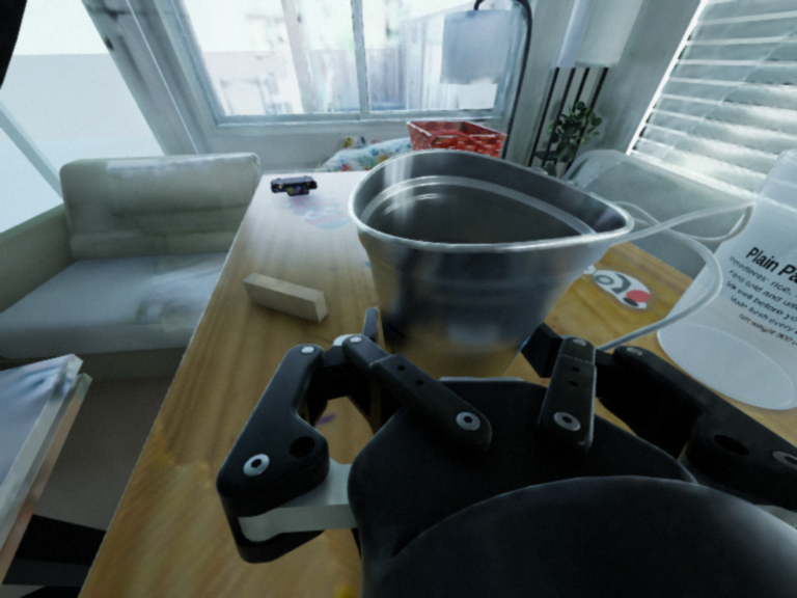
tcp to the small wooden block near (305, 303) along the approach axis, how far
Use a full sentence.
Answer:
The approach-axis offset between the TCP and the small wooden block near (305, 303) is 5.9 centimeters.
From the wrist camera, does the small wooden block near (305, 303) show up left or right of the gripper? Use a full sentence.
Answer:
The side of the gripper that the small wooden block near (305, 303) is on is the left.
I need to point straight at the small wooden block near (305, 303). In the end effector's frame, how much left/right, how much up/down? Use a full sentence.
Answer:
Aligning the claw with the small wooden block near (305, 303) in gripper coordinates takes 10.5 centimeters to the left and 1.6 centimeters down.
